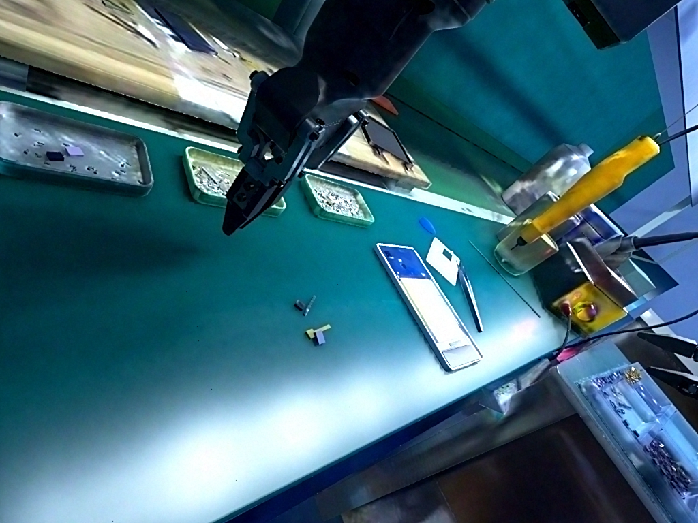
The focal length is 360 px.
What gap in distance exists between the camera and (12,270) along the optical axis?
0.194 metres

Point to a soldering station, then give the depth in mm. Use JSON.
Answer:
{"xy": [566, 271], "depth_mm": 695}

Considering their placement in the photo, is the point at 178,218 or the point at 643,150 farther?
the point at 643,150

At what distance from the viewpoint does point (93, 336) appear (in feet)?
0.645

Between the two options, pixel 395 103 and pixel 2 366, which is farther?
pixel 395 103

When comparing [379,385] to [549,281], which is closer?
[379,385]

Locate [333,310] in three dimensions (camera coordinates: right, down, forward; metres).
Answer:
(-0.014, 0.044, 0.327)

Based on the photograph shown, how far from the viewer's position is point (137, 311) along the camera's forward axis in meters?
0.220

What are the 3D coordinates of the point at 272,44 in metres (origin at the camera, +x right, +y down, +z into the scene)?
(-0.124, -0.351, 0.588)

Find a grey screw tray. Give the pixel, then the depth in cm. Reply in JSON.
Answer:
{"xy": [40, 134], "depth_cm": 25.4}

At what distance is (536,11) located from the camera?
1.607m

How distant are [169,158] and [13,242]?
150mm

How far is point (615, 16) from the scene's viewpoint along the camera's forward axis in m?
0.131

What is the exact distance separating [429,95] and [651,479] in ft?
5.314

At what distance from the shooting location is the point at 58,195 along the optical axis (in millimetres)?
237

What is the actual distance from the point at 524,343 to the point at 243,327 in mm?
440

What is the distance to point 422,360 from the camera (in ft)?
1.179

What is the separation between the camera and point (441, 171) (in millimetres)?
922

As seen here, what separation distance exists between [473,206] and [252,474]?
794mm
